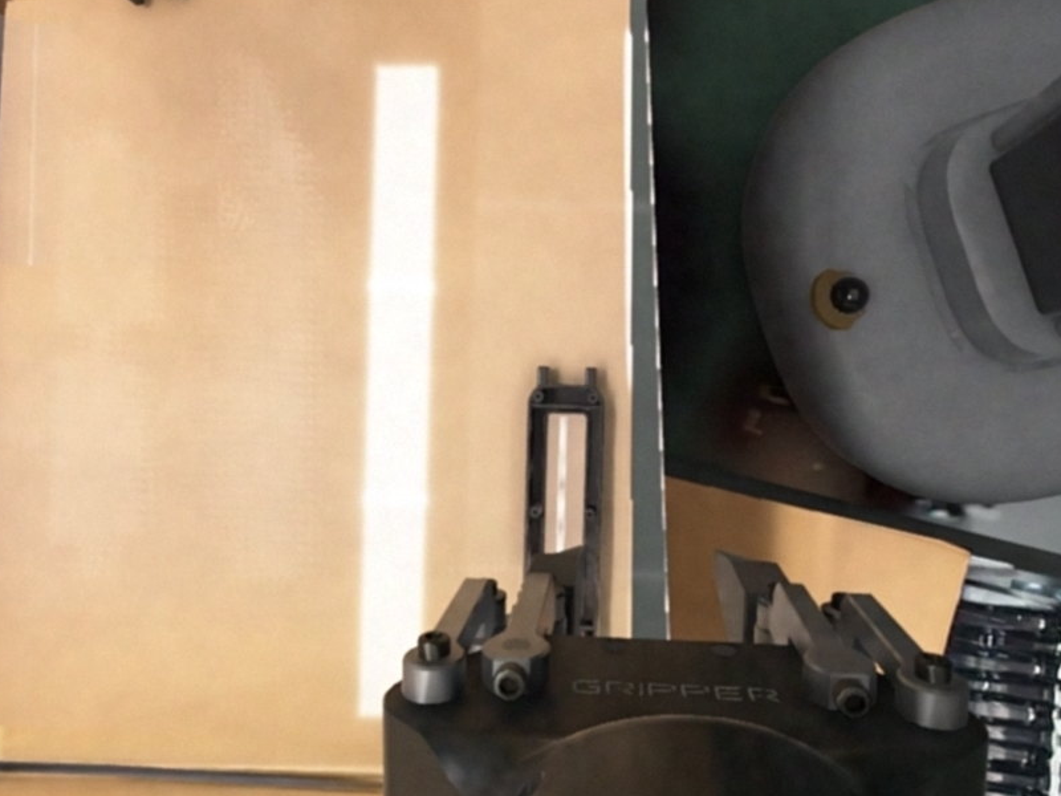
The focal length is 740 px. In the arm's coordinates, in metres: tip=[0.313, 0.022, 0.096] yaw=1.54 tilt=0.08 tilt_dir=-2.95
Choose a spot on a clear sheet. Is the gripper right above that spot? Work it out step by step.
Clear sheet: pixel (48, 129)
Spot straight below the gripper: (645, 508)
Offset right in the picture ≈ -0.269 m
Offset up in the picture ≈ 0.161 m
Picture right, in the arm's axes = (cos(yaw), sin(yaw)) = (cos(1.54), sin(1.54)) = (0.031, 1.000)
Picture up, in the arm's axes = (-sin(yaw), cos(yaw)) = (-1.000, 0.031)
Move = offset right × picture right + offset up × picture up = -0.269 × (0.031, 1.000) + 0.161 × (-1.000, 0.031) = (-0.169, -0.264) m
New position = tip + move = (0.313, 0.022) + (-0.169, -0.264) = (0.144, -0.242) m
Distance to move = √((-0.169)² + (-0.264)²) = 0.313 m
Lined up (within 0.02 m)? 0.313 ≥ 0.02, so no
